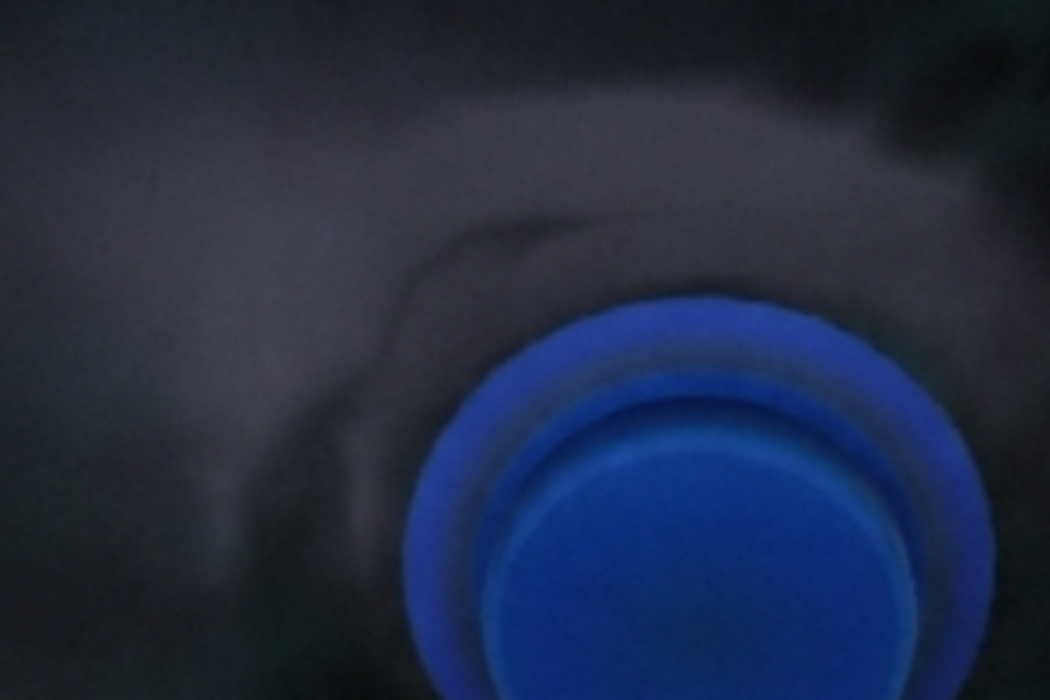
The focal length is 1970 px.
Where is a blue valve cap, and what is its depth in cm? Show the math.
Pixel: (666, 519)
Edge pixels: (483, 589), (912, 589)
Size in pixels = 912 - 483 = 429 px
Actual size ≈ 3.6 cm
Depth = focal length * actual size / size in pixels = 1970 * 3.6 / 429 = 16.5 cm
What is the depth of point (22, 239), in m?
0.16
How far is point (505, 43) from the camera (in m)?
0.16
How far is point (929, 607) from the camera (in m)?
0.17
